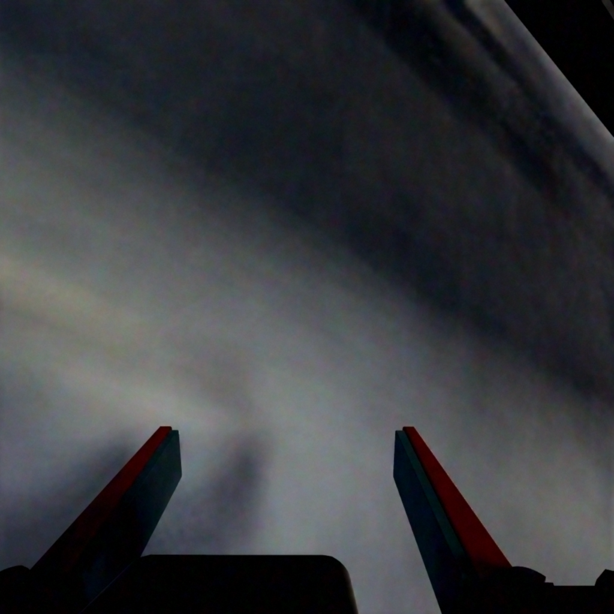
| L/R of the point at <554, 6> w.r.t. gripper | right |
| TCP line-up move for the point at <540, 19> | right 8.9in, then up 10.9in |
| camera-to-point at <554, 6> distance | 13.2in |
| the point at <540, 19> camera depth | 13.6in |
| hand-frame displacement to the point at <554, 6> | right 9.1in, then up 11.1in, then forward 9.6in |
